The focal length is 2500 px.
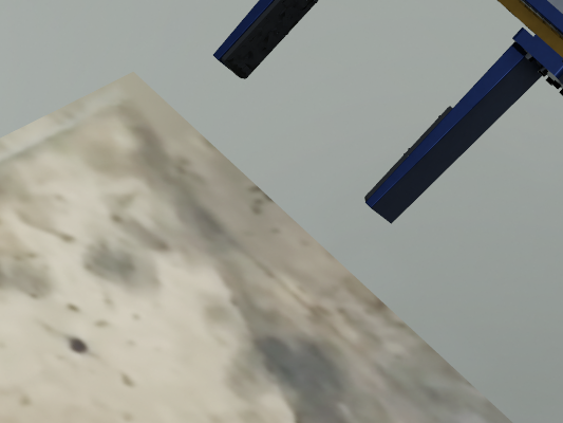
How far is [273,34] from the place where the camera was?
105.1 centimetres

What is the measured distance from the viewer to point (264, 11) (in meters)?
1.038

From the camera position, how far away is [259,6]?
40.87 inches

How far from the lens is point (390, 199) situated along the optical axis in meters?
1.005

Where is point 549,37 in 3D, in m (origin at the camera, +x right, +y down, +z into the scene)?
(0.106, -0.068, 0.985)

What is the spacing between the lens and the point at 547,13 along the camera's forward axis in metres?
0.983

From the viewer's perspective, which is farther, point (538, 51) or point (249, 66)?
point (249, 66)

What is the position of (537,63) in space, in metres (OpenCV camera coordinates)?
(0.103, -0.059, 1.004)

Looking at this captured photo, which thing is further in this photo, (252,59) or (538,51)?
(252,59)

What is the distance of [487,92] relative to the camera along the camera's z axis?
993 millimetres

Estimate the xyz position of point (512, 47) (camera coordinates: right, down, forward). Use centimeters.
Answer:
(9.2, -6.5, 99.4)

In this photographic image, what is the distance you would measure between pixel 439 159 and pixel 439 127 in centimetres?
1.7

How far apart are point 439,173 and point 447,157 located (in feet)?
0.033

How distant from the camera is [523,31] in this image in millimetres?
988

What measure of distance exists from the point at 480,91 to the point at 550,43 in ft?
0.112

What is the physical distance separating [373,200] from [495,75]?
0.070m

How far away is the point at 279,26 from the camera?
1050mm

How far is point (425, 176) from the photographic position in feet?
3.315

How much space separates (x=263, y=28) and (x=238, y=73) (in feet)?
0.080

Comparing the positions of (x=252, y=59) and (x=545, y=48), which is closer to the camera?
(x=545, y=48)

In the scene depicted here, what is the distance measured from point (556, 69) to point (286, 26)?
5.17 inches
